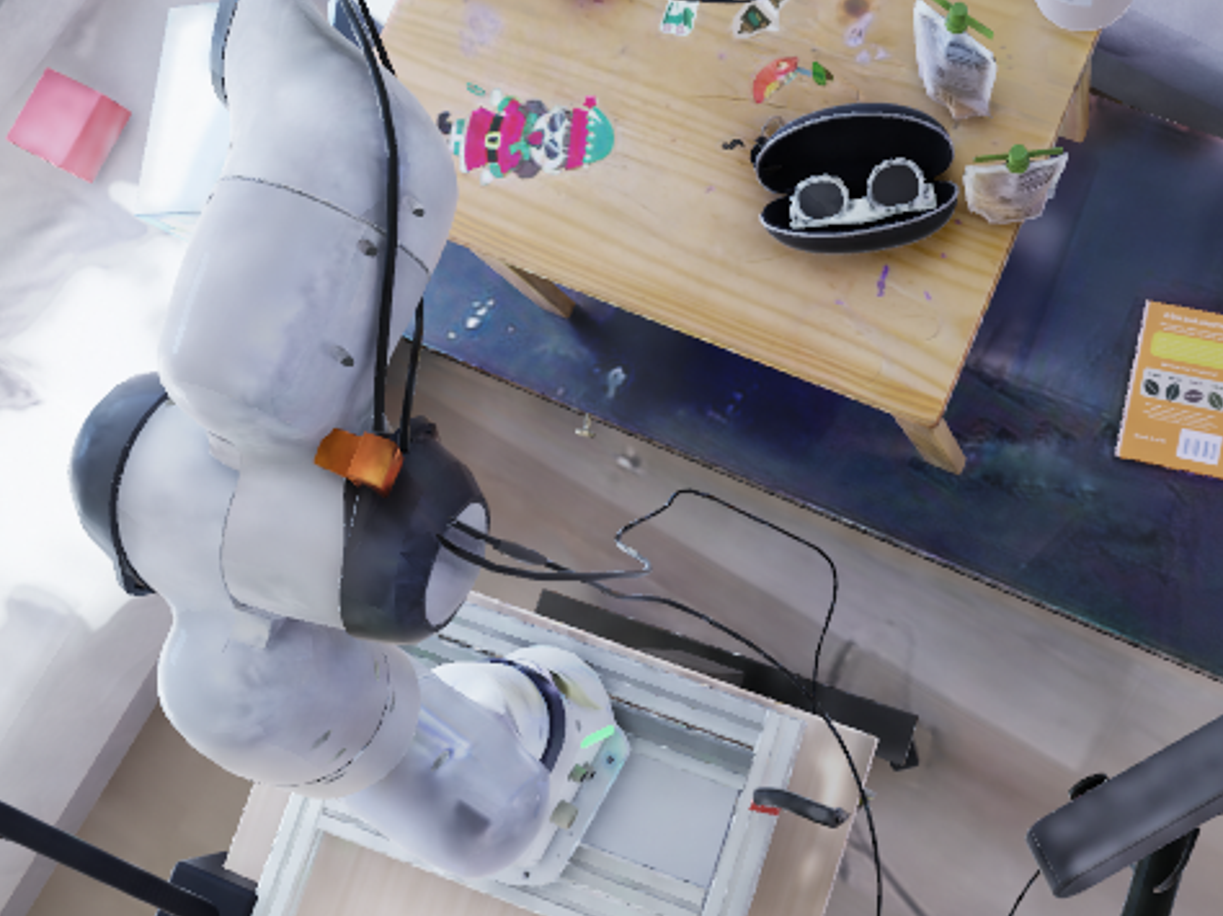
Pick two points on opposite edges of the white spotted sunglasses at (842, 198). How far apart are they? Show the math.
Actual size ≈ 11.2 cm
Edge pixels: (790, 210), (923, 181)
Apparent size = sqrt((923 - 790)^2 + (210 - 181)^2) = 136 px
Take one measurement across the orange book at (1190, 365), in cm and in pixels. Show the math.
Actual size ≈ 19.2 cm
Edge pixels: (1170, 466), (1202, 310)
Apparent size = sqrt((1202 - 1170)^2 + (466 - 310)^2) = 159 px
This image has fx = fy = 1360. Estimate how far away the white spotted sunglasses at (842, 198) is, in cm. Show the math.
Depth = focal length * actual size / apparent size = 1360 * 11.2 / 136 = 112.0 cm
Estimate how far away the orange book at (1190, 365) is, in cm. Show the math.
Depth = focal length * actual size / apparent size = 1360 * 19.2 / 159 = 164.2 cm
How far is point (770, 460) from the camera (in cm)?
167.2
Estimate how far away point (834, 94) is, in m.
1.170
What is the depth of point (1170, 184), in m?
1.659
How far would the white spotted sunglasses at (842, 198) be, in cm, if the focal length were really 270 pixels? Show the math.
Depth = focal length * actual size / apparent size = 270 * 11.2 / 136 = 22.2 cm
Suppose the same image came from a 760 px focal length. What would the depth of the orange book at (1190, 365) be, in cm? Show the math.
Depth = focal length * actual size / apparent size = 760 * 19.2 / 159 = 91.8 cm
